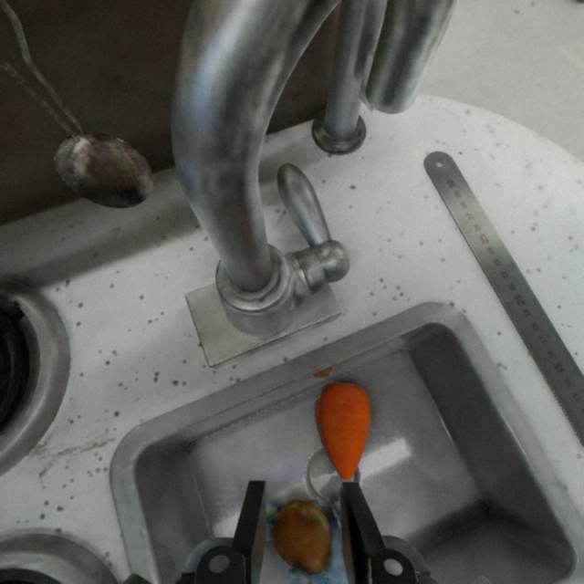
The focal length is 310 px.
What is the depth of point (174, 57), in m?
0.175
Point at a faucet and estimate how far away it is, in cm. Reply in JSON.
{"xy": [254, 56], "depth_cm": 4.9}
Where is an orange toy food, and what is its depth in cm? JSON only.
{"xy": [338, 423], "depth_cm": 24.5}
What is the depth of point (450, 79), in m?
1.000
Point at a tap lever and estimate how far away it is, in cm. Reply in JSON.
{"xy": [325, 253], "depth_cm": 17.3}
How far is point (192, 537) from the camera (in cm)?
21.6
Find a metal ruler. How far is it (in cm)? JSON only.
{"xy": [557, 380], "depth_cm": 20.6}
